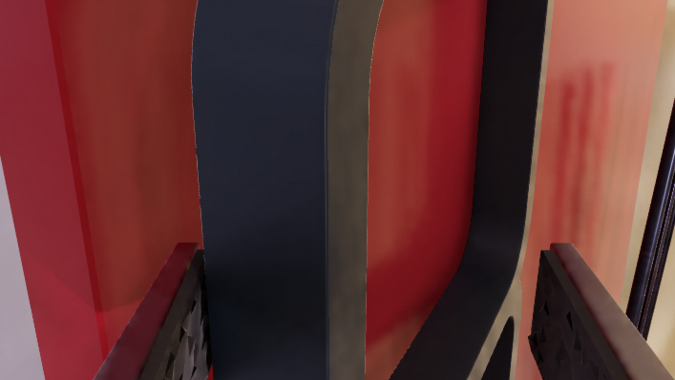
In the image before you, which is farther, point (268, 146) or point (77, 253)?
point (77, 253)

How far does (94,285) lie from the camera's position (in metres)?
0.14

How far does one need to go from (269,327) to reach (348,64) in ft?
0.15

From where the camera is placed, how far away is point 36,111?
0.415 ft

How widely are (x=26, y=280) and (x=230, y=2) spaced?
85mm

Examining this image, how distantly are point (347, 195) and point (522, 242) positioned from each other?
198 mm

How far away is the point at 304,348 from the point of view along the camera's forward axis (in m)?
0.12

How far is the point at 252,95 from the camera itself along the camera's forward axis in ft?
0.34

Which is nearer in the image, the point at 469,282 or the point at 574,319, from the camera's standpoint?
the point at 574,319

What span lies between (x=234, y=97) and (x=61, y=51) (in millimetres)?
36

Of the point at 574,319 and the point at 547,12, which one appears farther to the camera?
the point at 547,12

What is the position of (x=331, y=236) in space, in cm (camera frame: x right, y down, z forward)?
(-0.1, 0.7, 10.8)

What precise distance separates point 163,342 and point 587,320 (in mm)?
64

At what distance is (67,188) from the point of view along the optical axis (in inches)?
5.10

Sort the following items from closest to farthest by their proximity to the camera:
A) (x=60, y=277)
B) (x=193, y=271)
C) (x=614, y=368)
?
(x=614, y=368) → (x=193, y=271) → (x=60, y=277)

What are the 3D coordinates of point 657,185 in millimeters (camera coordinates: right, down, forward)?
(245, -3, 526)

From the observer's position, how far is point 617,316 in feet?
0.35

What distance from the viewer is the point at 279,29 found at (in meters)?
0.10

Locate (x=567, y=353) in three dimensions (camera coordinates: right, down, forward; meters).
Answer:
(0.037, 0.027, 0.113)

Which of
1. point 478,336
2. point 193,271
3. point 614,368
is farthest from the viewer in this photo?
point 478,336

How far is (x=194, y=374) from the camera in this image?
0.383 feet

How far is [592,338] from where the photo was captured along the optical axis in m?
0.10

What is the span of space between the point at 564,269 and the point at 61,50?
0.10 meters
